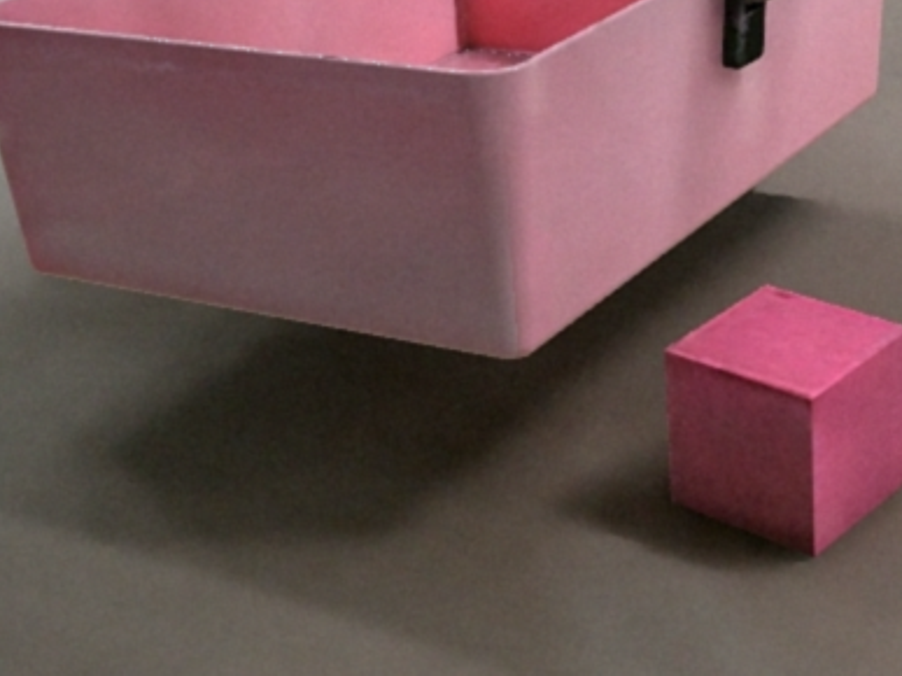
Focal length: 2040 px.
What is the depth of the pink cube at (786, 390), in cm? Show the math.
True span ~ 9.1 cm
Endpoints: (786, 291), (786, 547)
Apparent span = 547 - 291 = 256 px
Depth = focal length * true span / apparent span = 2040 * 9.1 / 256 = 72.5 cm
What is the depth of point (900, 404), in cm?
69.7
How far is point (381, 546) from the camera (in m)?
0.692
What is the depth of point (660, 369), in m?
0.798
